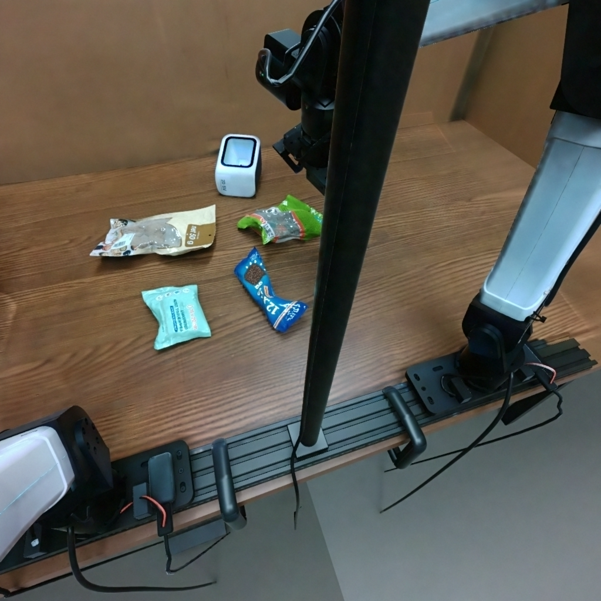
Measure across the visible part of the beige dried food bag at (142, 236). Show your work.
Real size ~ 21.5 cm
Endpoints: (99, 243), (215, 227)
Apparent size = sqrt((215 - 99)**2 + (243 - 227)**2) = 117 px
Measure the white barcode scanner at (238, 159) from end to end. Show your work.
Real size ~ 14.0 cm
Endpoints: (236, 195), (241, 135)
Apparent size = sqrt((241 - 236)**2 + (195 - 135)**2) = 60 px
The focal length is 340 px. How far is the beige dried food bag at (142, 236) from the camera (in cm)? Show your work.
Distance from the camera = focal length * real size / apparent size = 340 * 21.5 / 117 = 62.5 cm
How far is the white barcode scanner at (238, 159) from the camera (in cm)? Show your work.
Distance from the camera = focal length * real size / apparent size = 340 * 14.0 / 60 = 79.3 cm
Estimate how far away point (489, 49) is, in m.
0.94
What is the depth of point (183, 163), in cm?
88.2
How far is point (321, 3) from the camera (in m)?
0.74
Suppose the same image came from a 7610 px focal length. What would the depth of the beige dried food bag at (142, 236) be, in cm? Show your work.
Distance from the camera = focal length * real size / apparent size = 7610 * 21.5 / 117 = 1398.4 cm
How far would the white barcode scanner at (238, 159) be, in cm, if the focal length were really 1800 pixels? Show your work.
Distance from the camera = focal length * real size / apparent size = 1800 * 14.0 / 60 = 420.0 cm
